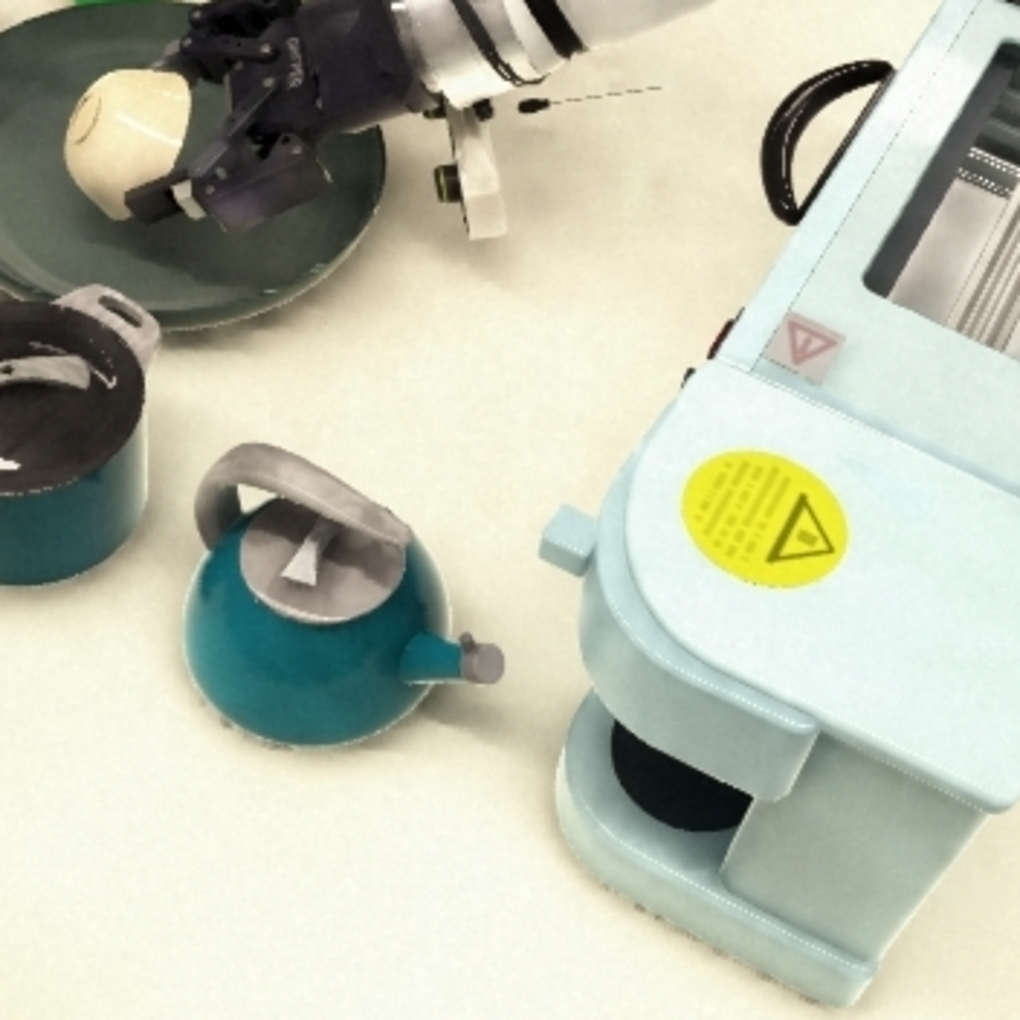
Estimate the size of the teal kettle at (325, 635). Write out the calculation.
Physical size ≈ 14.3 cm
Edges: (208, 471), (390, 727)
Size in the image = √((390 - 208)² + (727 - 471)²) = 314 px
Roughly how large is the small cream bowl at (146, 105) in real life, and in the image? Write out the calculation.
Physical size ≈ 7.5 cm
Edges: (81, 186), (177, 75)
Size in the image = √((177 - 81)² + (186 - 75)²) = 147 px
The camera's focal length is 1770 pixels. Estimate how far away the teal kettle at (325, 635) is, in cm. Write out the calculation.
Depth = focal length · physical size / size in the image = 1770 · 14.3 / 314 = 80.6 cm
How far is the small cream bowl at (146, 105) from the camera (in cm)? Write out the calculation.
Depth = focal length · physical size / size in the image = 1770 · 7.5 / 147 = 90.3 cm
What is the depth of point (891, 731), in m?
0.61
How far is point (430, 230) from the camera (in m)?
1.01
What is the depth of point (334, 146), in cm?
102.8
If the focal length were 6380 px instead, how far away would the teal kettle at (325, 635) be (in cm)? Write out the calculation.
Depth = focal length · physical size / size in the image = 6380 · 14.3 / 314 = 290.6 cm
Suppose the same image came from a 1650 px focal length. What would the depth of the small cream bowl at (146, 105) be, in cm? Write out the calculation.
Depth = focal length · physical size / size in the image = 1650 · 7.5 / 147 = 84.2 cm
